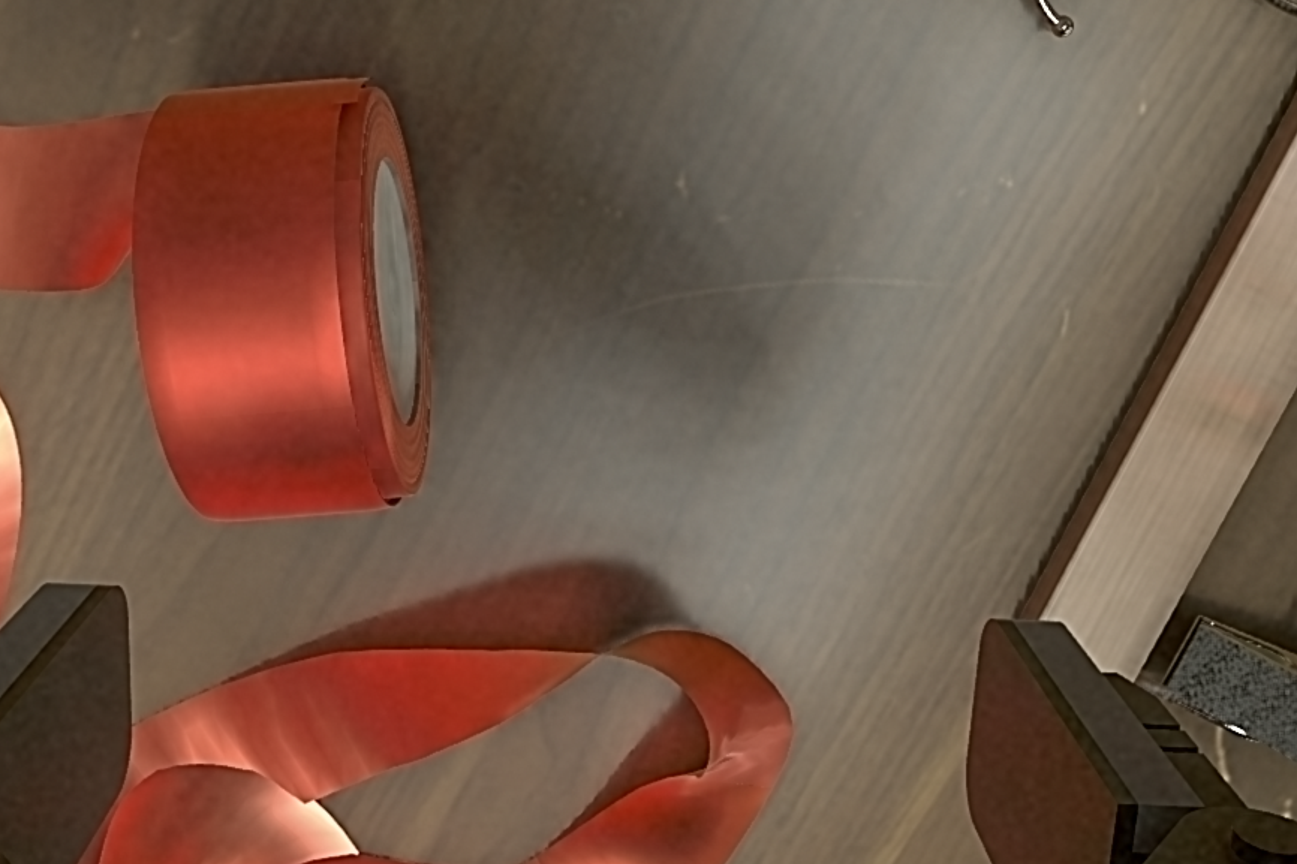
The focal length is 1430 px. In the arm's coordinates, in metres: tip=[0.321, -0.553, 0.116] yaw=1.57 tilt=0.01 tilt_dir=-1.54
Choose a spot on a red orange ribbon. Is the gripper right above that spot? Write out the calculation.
Red orange ribbon: pixel (309, 315)
Where the gripper would land: (580, 306)
Gap right in the picture ≈ -0.046 m
Gap up in the picture ≈ 0.014 m
Picture right, in the arm's axes = (cos(yaw), sin(yaw)) = (cos(1.57), sin(1.57)) = (0.001, 1.000)
Picture up, in the arm's axes = (-sin(yaw), cos(yaw)) = (-1.000, 0.001)
Move = gap right × picture right + gap up × picture up = -0.046 × (0.001, 1.000) + 0.014 × (-1.000, 0.001) = (-0.014, -0.046) m
New position = tip + move = (0.321, -0.553) + (-0.014, -0.046) = (0.307, -0.599) m
Length of the move = √((-0.014)² + (-0.046)²) = 0.048 m
Lined up (within 0.02 m)? 0.048 ≥ 0.02, so no
